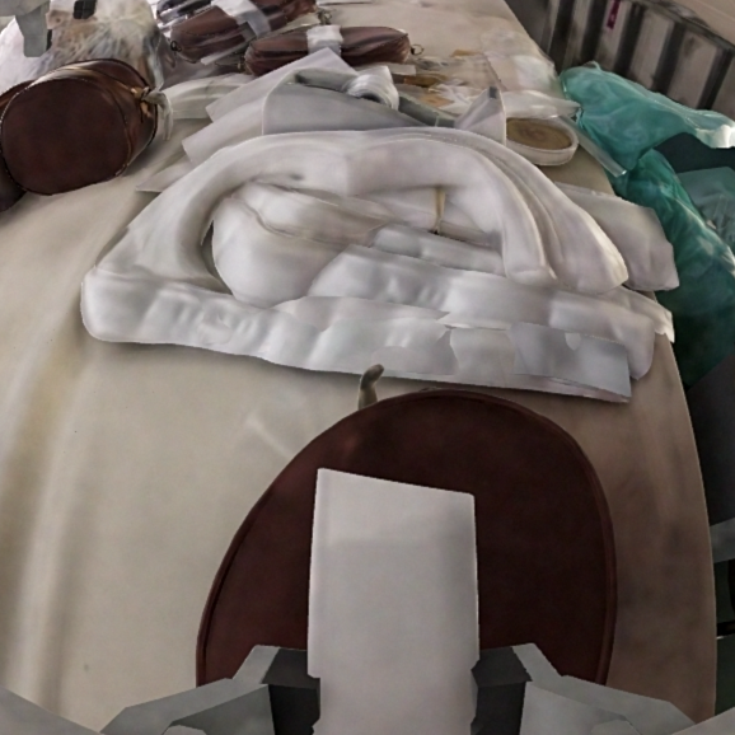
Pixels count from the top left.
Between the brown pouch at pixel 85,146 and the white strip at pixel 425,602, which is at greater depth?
the brown pouch
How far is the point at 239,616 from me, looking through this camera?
~5.7 inches
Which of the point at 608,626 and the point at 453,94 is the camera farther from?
the point at 453,94
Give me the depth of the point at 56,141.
~14.7 inches
